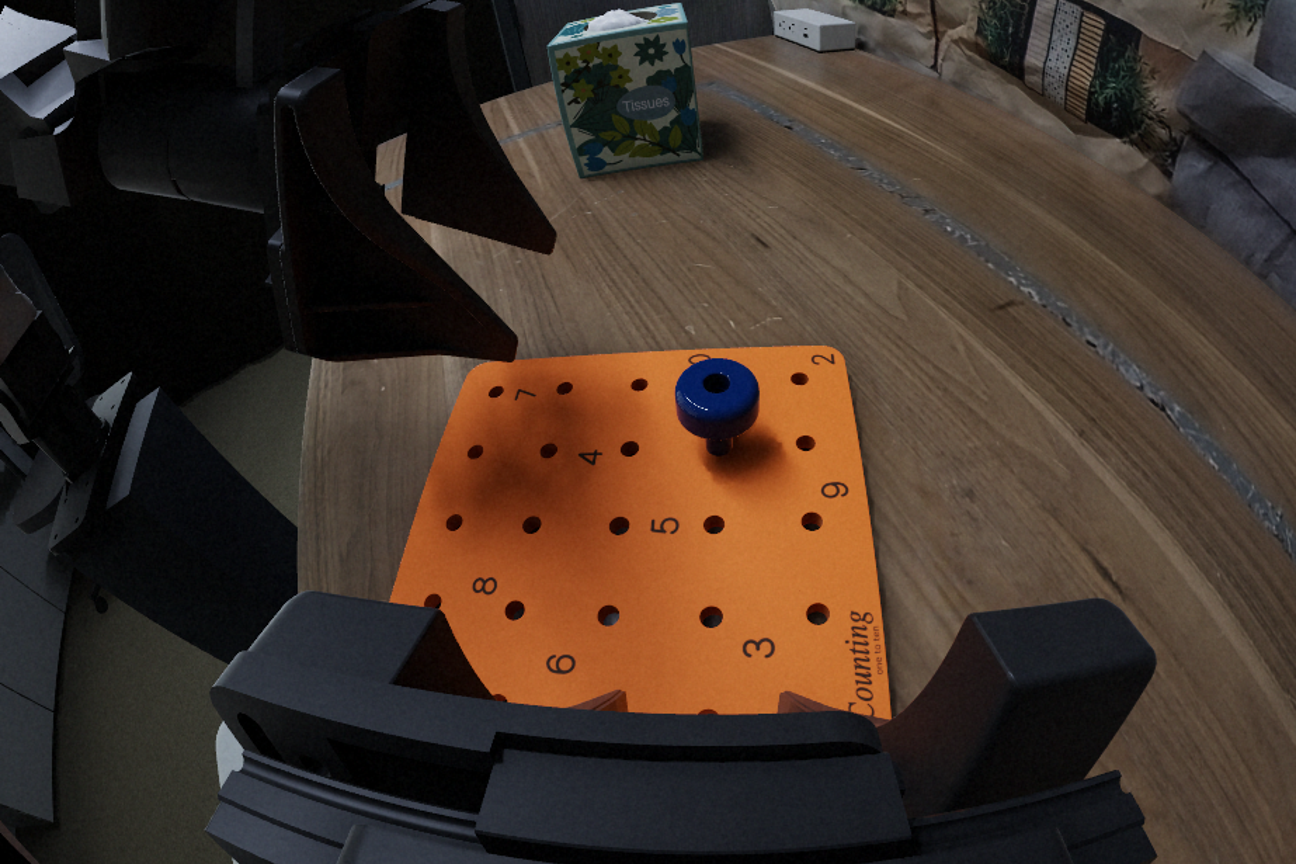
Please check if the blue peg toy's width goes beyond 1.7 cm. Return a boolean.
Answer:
True
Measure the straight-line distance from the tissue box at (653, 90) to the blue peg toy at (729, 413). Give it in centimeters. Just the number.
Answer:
33.3
